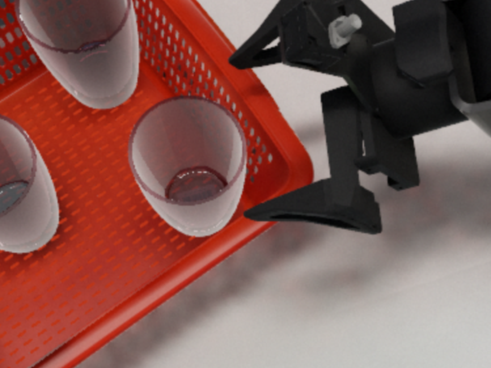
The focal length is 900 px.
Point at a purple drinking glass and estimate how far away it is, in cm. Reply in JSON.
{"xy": [174, 165], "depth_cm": 67.5}
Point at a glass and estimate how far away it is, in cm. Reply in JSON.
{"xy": [13, 215], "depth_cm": 57.0}
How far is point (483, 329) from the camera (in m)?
0.700
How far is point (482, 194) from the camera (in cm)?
73.0
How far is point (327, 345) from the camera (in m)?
0.686
